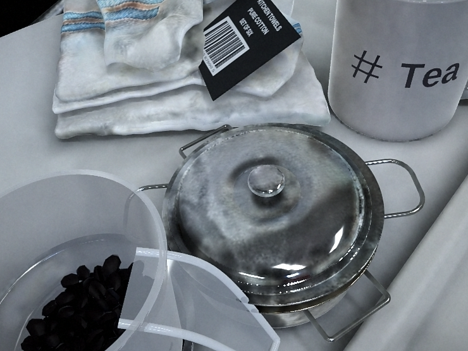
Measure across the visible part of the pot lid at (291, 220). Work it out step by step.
Real span: about 8.9 cm
Opposite edges: (191, 156), (352, 259)
Span in the image = sqrt((352 - 191)^2 + (259 - 156)^2) = 191 px
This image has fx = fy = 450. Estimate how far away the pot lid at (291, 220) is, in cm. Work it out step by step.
Depth = focal length * real span / span in the image = 450 * 8.9 / 191 = 21.0 cm
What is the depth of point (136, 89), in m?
0.30
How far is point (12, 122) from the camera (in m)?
0.33
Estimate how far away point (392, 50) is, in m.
0.23
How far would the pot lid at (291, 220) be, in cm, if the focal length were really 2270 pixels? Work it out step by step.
Depth = focal length * real span / span in the image = 2270 * 8.9 / 191 = 105.8 cm
